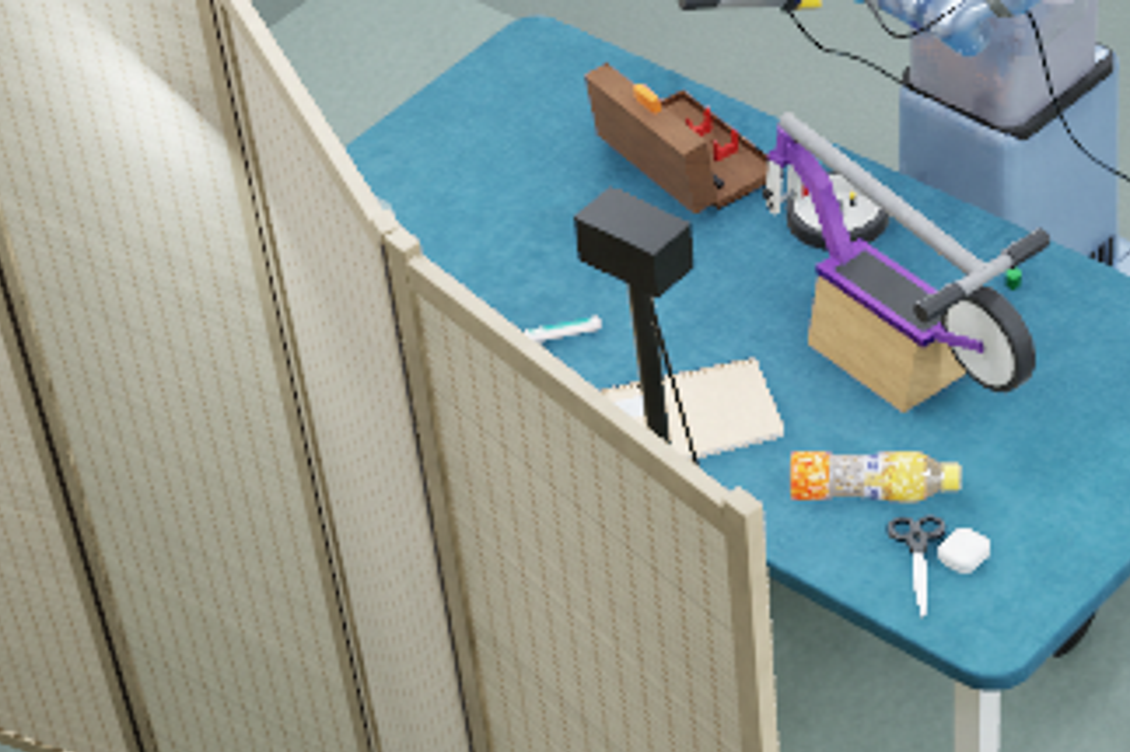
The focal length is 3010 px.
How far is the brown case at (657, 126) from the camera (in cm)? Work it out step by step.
Physical size: about 27.5 cm
Edge pixels: (591, 73), (744, 195)
Size in pixels = sqrt((744 - 591)^2 + (195 - 73)^2) = 196 px
Distance = focal length * physical size / size in pixels = 3010 * 27.5 / 196 = 422.3 cm
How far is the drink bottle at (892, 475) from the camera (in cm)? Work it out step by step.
Physical size: about 20.3 cm
Edge pixels: (790, 475), (957, 475)
Size in pixels = 957 - 790 = 167 px
Distance = focal length * physical size / size in pixels = 3010 * 20.3 / 167 = 365.9 cm
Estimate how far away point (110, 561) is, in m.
4.172
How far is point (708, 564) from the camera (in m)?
2.553
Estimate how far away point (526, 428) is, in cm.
271.8
